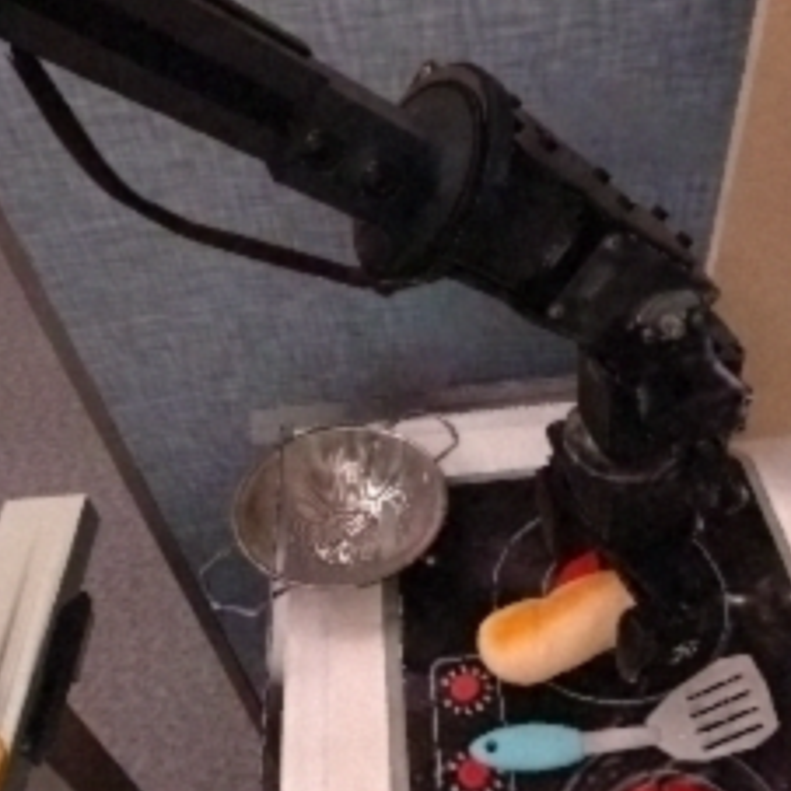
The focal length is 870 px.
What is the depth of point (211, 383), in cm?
54.5
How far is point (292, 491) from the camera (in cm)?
43.5
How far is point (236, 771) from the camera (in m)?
1.005
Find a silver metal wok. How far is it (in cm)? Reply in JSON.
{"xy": [327, 498], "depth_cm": 44.1}
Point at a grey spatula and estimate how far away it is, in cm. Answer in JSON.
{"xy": [551, 740], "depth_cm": 34.7}
